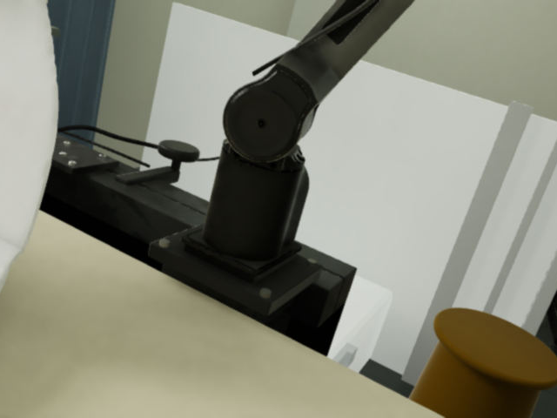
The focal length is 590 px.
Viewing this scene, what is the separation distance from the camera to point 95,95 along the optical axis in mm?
2537

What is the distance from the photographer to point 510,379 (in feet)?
3.94

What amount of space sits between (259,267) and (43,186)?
18.2 centimetres

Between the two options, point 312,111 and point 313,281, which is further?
point 313,281

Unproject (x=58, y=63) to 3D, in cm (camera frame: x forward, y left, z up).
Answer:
(227.7, 84.5, 56.1)

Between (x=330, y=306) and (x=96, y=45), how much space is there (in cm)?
217.2

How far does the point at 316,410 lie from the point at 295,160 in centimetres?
20.0

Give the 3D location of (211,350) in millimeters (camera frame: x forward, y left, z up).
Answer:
(431, 49, -104)

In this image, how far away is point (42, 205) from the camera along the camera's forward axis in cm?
83.3

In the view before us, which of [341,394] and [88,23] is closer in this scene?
[341,394]

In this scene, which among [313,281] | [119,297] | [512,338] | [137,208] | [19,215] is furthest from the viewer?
[512,338]

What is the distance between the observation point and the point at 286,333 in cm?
69.0

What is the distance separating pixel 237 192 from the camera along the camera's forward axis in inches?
18.96

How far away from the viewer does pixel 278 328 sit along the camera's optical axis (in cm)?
65.7

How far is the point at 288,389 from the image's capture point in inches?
16.20

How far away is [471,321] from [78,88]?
1797 mm

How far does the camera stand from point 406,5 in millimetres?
438

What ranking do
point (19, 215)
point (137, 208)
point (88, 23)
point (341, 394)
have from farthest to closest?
point (88, 23) > point (137, 208) > point (341, 394) > point (19, 215)

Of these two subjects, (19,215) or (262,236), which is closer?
(19,215)

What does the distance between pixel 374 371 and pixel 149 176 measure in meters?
1.36

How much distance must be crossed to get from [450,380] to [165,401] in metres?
1.06

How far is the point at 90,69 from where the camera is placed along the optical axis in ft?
8.15

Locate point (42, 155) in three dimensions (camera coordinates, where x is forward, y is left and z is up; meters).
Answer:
(0.405, 0.162, 0.037)
